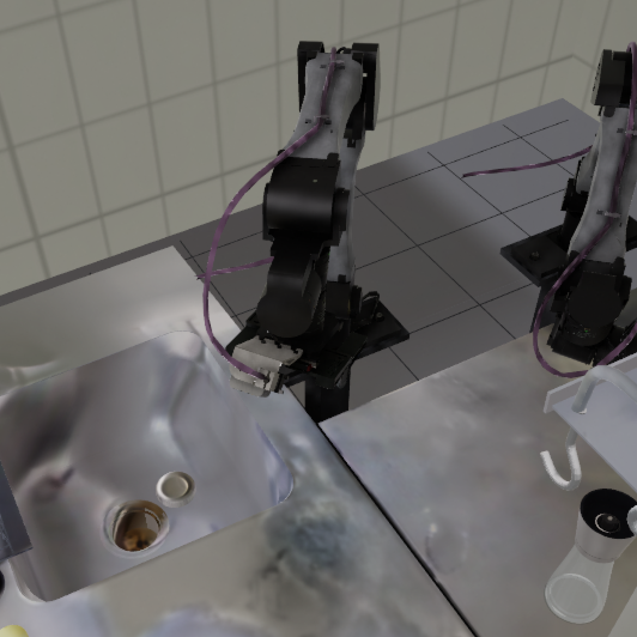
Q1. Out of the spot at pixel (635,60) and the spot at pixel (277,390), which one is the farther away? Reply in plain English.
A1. For the spot at pixel (635,60) versus the spot at pixel (277,390), the deeper object is the spot at pixel (635,60).

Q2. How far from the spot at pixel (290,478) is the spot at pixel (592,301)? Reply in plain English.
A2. distance from the spot at pixel (592,301) to the spot at pixel (290,478) is roughly 42.8 centimetres

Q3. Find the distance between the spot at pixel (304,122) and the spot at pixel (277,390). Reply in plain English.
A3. A straight line from the spot at pixel (304,122) to the spot at pixel (277,390) would be 28.7 centimetres long.

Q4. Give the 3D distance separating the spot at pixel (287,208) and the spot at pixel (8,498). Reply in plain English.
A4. The spot at pixel (287,208) and the spot at pixel (8,498) are 56.3 centimetres apart.

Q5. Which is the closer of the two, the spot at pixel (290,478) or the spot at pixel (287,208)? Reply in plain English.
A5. In the comparison between the spot at pixel (290,478) and the spot at pixel (287,208), the closer to the camera is the spot at pixel (287,208).

